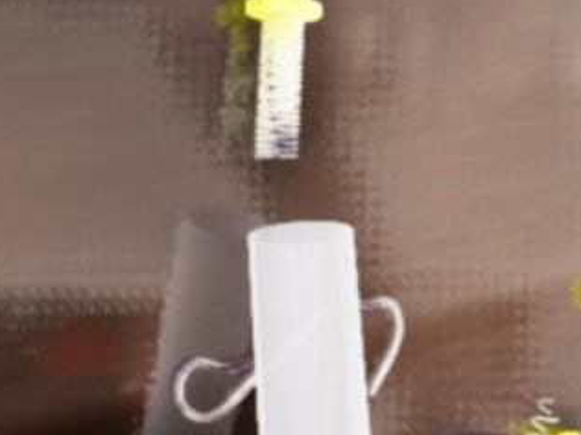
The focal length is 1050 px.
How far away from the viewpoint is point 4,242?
0.178m

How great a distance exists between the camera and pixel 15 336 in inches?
7.08

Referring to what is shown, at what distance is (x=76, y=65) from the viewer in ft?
0.595

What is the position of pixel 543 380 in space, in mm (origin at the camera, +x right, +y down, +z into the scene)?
(55, 36, 233)

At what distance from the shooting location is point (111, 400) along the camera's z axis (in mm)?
188

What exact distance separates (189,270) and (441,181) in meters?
0.058

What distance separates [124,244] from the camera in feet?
0.615

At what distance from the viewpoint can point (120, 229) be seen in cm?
18.7

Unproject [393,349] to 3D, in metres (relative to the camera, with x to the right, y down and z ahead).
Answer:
(0.021, 0.026, 0.212)

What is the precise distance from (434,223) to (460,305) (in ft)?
0.060

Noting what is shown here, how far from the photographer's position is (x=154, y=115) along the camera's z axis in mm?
188

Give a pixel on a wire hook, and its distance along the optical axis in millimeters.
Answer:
(213, 365), 195 millimeters

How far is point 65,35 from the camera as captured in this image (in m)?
0.180
